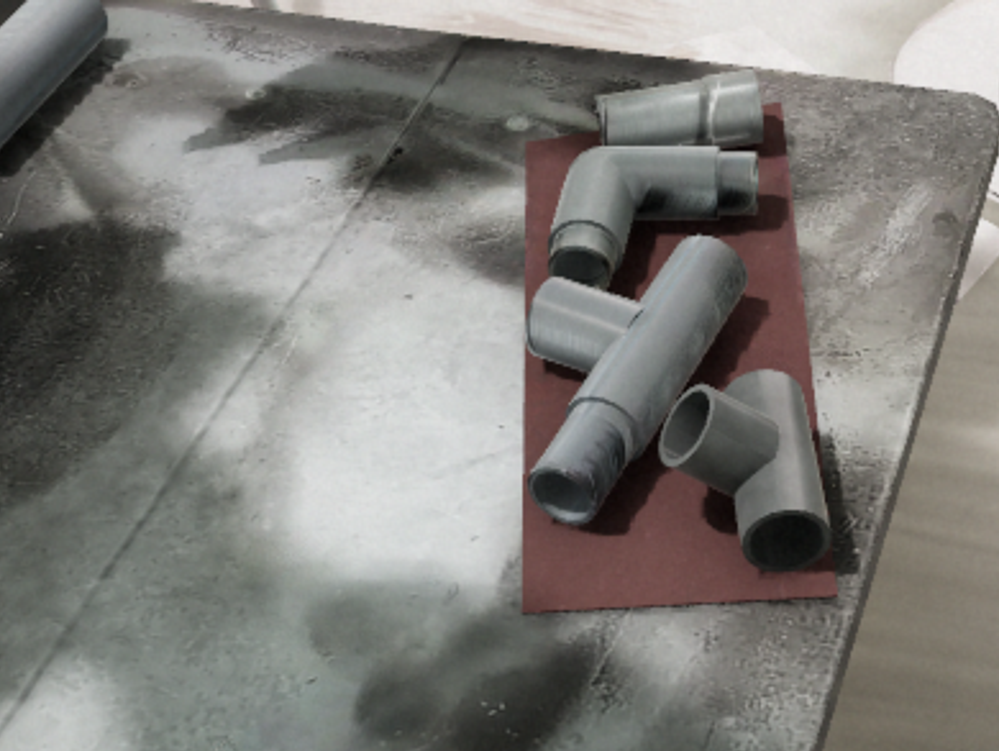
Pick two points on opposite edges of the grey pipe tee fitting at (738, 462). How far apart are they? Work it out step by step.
True size: about 5.4 cm
Edge pixels: (724, 391), (760, 568)
Size in the image = sqrt((760 - 724)^2 + (568 - 391)^2) = 181 px
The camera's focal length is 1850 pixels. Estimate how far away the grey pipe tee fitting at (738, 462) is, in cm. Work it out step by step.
Distance from the camera = focal length * true size / size in the image = 1850 * 5.4 / 181 = 55.2 cm
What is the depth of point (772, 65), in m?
1.222
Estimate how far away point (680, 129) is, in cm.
69.4
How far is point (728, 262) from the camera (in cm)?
62.5
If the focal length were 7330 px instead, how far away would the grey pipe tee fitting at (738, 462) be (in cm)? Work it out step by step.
Distance from the camera = focal length * true size / size in the image = 7330 * 5.4 / 181 = 218.7 cm
